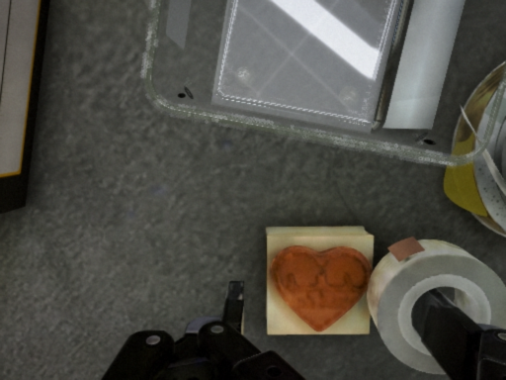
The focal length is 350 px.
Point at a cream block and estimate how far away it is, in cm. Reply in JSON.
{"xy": [327, 277], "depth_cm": 16.7}
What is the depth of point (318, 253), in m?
0.17
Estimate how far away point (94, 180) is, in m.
0.18
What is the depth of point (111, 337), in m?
0.20
